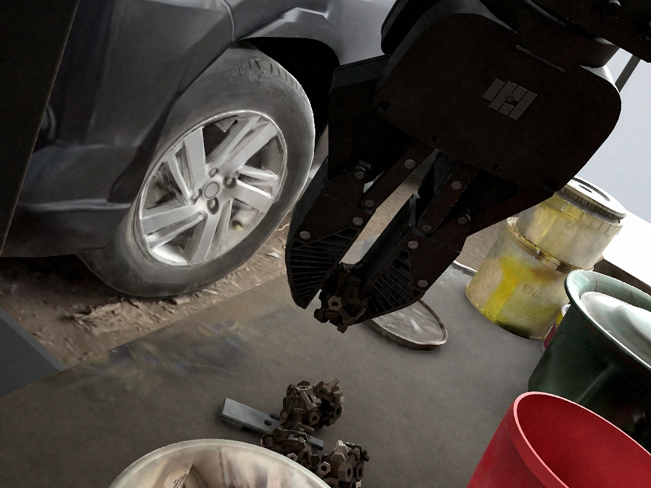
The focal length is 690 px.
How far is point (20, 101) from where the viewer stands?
1.946ft

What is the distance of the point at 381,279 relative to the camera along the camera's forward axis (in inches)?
12.18

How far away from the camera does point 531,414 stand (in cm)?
41.9

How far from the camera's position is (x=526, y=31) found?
0.676ft

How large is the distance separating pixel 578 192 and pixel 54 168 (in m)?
0.836

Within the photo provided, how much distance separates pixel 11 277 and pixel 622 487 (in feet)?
4.668

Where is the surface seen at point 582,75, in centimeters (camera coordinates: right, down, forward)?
(8.0, -5.2, 21.5)

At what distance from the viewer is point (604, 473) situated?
0.421m

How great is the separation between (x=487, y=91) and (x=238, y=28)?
113.9 centimetres

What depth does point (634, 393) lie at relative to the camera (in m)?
0.500

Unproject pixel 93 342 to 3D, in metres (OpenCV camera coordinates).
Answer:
(-0.492, 0.210, 1.471)

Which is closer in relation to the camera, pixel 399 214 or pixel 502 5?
pixel 502 5

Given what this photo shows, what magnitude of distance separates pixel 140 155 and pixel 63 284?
50.4 centimetres

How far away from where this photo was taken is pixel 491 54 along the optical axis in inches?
8.40

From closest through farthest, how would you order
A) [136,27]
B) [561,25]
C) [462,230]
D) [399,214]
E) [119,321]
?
[561,25] < [462,230] < [399,214] < [136,27] < [119,321]

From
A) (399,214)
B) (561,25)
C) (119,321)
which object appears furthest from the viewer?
(119,321)

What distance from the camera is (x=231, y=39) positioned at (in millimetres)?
1284

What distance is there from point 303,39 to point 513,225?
125.4 cm

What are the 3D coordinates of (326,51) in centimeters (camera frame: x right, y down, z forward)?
(0.3, -51.0, 183.0)

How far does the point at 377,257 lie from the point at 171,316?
1438 mm

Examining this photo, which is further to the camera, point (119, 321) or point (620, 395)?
point (119, 321)

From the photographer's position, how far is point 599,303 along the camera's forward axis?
0.591m

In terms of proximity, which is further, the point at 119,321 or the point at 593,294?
the point at 119,321
